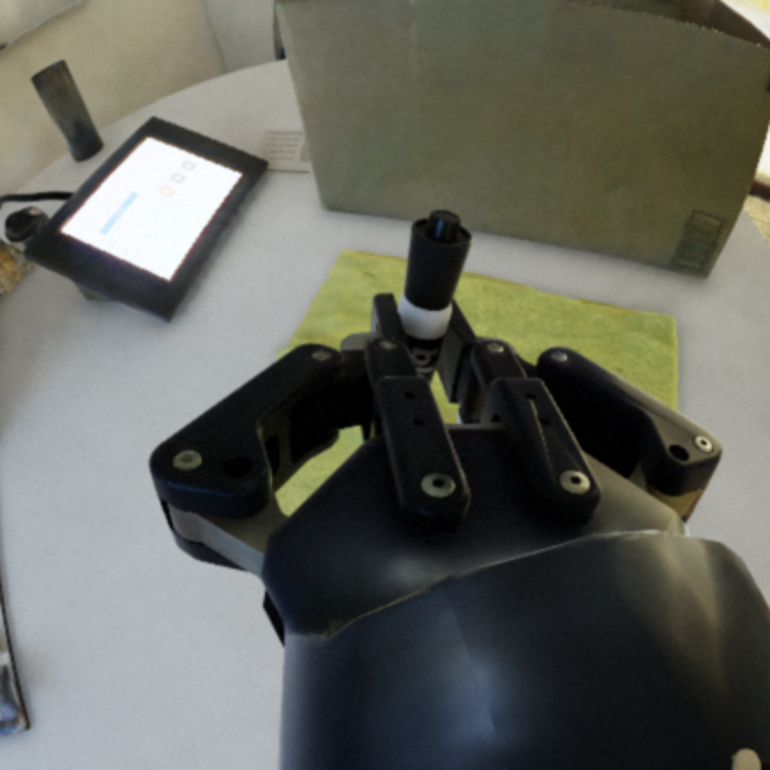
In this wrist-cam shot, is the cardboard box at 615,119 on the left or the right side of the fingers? Right.
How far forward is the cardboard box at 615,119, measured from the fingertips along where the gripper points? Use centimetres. 23.6 centimetres.
